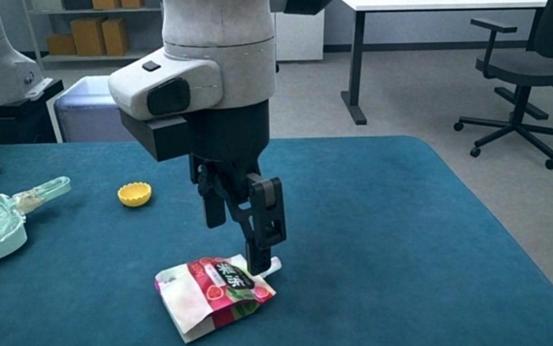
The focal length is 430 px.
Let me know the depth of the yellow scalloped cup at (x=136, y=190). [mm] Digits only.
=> 660
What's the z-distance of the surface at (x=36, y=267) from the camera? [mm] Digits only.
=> 521
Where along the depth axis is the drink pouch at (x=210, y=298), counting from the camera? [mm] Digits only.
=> 432
